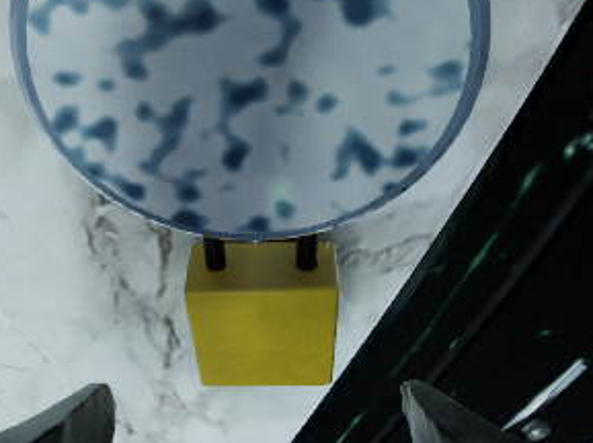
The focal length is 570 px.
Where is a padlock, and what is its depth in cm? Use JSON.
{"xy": [286, 318], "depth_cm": 16.4}
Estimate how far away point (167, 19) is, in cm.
6.4
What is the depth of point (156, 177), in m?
0.08
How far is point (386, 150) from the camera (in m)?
0.08
